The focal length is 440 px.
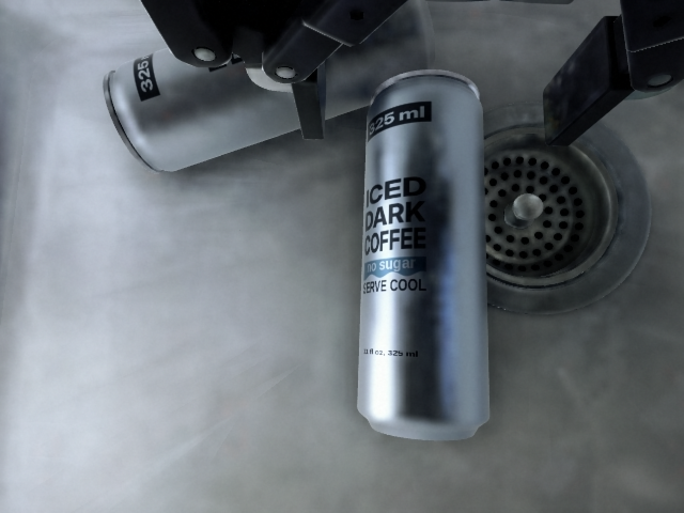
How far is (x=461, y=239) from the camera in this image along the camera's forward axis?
0.589ft

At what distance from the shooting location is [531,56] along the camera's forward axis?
0.25 metres

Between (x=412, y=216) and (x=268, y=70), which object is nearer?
(x=268, y=70)

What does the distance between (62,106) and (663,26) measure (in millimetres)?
299

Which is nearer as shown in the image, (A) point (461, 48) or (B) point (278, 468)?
(B) point (278, 468)

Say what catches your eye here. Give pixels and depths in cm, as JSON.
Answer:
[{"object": "silver can", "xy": [419, 176], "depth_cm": 18.3}]

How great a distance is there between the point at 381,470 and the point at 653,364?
14.2 cm

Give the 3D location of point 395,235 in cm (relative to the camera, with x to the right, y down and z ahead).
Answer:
(2.2, -0.9, 18.2)

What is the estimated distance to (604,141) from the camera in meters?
0.23

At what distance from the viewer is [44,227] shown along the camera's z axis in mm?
254

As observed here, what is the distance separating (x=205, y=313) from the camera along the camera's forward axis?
0.24 meters

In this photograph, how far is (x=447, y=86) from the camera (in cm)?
19.1

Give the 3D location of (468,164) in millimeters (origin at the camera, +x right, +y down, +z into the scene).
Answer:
(54, -40, 188)

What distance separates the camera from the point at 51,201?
25.6 centimetres

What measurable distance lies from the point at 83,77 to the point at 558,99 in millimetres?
268

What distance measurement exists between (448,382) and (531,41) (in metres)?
0.20

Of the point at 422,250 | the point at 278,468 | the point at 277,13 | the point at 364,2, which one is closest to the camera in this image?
the point at 364,2

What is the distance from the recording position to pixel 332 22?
8.4cm
